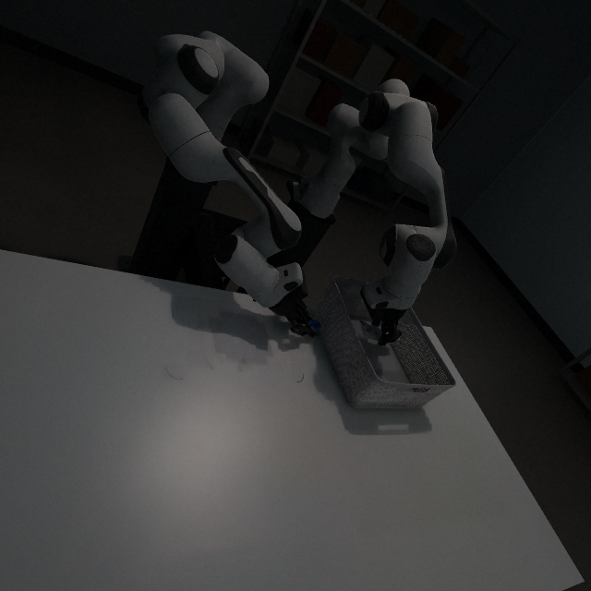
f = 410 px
checking depth order, point column 441, row 571 or point column 81, row 171 nearer the camera?
=> point column 441, row 571
What's the camera depth reading for point column 17, row 388, in cm? Number only.
=> 65.1
Can you tell how far point column 310, row 482 is from the camera, in cm? Number only.
=> 79.3
Along the viewing direction, how far away is point column 411, row 472, in cm? Number only.
=> 93.9
If I'm looking through this camera, how far away is point column 391, row 509, in cm? Number only.
=> 84.1
Give me the depth of point column 319, row 506. [cm] Number only.
=> 76.7
